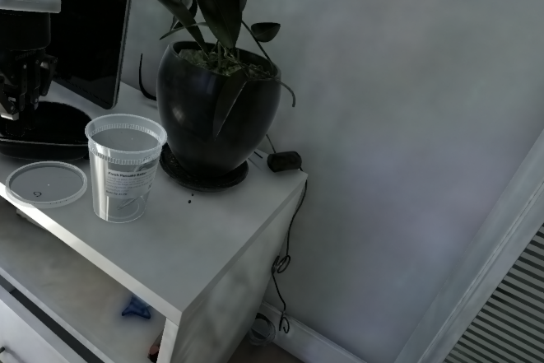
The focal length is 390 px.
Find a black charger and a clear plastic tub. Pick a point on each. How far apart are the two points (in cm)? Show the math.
Black charger: at (278, 158), depth ≈ 85.0 cm
Clear plastic tub: at (113, 176), depth ≈ 55.4 cm
Gap in the image plane ≈ 25.3 cm
Depth gap = 85.0 - 55.4 = 29.6 cm
Straight-line distance = √(gap in the image plane² + depth gap²) = √(25.3² + 29.6²) = 38.9 cm
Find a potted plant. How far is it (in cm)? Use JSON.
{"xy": [216, 115], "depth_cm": 58.2}
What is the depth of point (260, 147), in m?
1.002
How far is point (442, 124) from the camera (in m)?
0.794
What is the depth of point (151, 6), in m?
1.023
